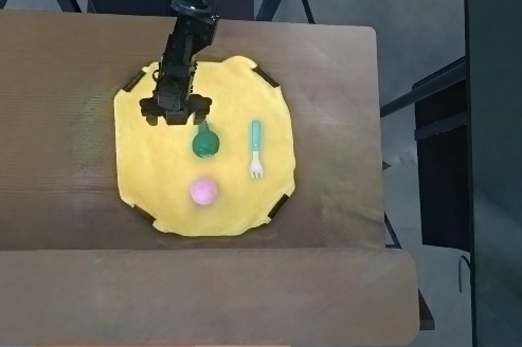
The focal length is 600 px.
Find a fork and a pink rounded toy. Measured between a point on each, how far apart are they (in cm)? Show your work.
Fork: pixel (256, 166), depth ≈ 100.7 cm
Pink rounded toy: pixel (204, 194), depth ≈ 95.5 cm
Offset across the image ≈ 8.8 cm
Depth offset = 100.7 - 95.5 = 5.2 cm
Total distance = √(offset across the image² + depth offset²) = √(8.8² + 5.2²) = 10.2 cm
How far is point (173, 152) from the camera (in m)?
1.00
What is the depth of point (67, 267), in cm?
81.9
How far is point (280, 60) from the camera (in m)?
1.07
